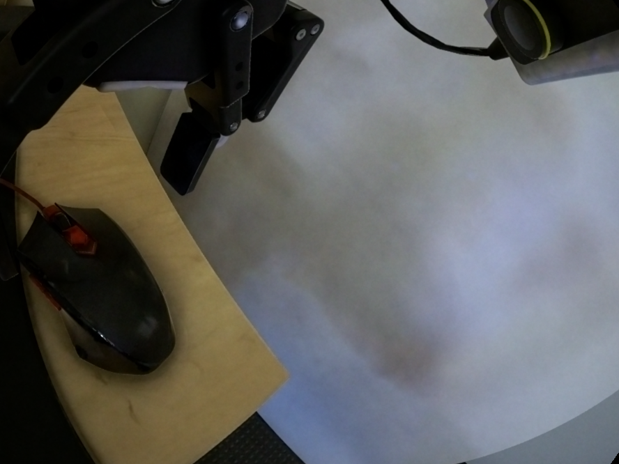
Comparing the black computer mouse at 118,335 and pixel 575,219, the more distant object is pixel 575,219.
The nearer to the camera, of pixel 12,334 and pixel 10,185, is pixel 12,334.
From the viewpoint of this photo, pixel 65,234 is 107 mm away.
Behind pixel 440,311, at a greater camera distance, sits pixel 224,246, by 252 mm.
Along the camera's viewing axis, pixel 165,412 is 111 mm out.
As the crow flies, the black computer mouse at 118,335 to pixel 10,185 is 142 mm.
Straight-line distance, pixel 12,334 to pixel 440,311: 537 mm.
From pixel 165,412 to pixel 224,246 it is 596 mm.
